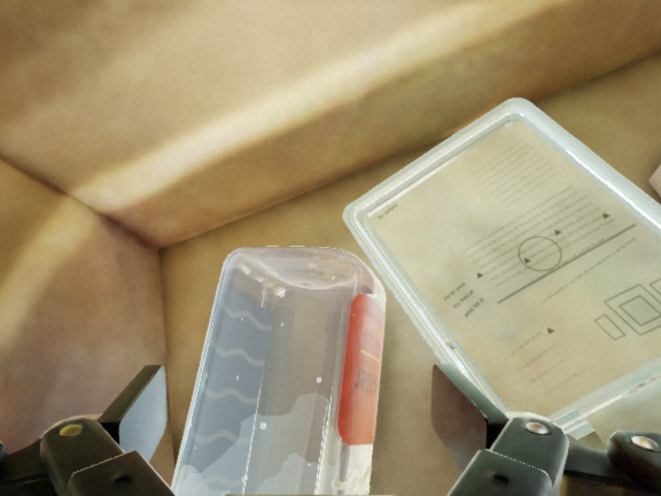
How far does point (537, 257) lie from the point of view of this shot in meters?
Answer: 0.168 metres
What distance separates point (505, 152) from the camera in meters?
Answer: 0.188 metres
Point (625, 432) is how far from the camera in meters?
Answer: 0.094 metres
